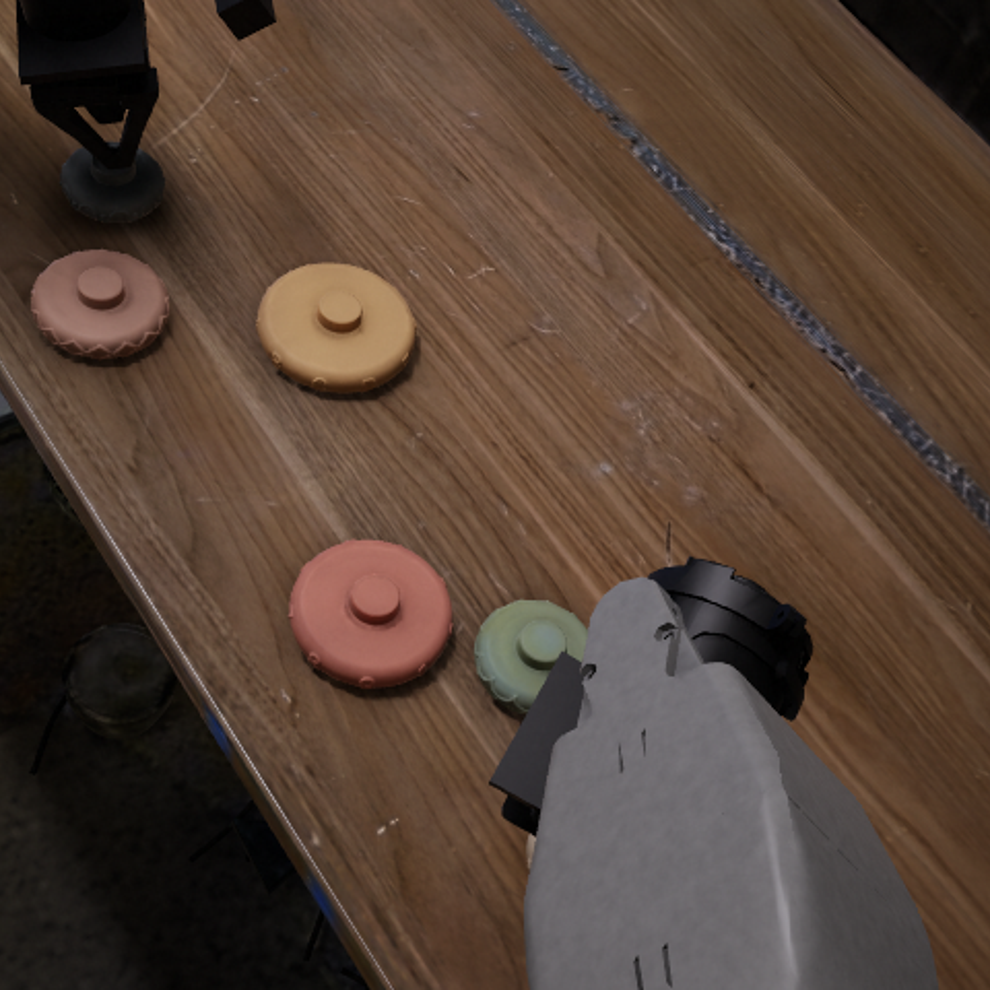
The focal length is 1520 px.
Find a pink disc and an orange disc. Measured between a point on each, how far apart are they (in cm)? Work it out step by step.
Pink disc: pixel (120, 298), depth ≈ 86.5 cm
Orange disc: pixel (376, 328), depth ≈ 89.9 cm
Gap across the image ≈ 14.2 cm
Depth gap = 89.9 - 86.5 = 3.4 cm
Distance = √(gap across the image² + depth gap²) = √(14.2² + 3.4²) = 14.6 cm
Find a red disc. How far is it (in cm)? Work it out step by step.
Position in the image: (345, 588)
Edge pixels: (289, 614), (451, 614)
Apparent size = 451 - 289 = 162 px
Physical size ≈ 8.4 cm
Depth = focal length × physical size / apparent size = 1520 × 8.4 / 162 = 78.8 cm
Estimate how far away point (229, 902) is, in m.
1.581
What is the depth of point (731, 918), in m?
0.394
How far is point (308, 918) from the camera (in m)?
1.590
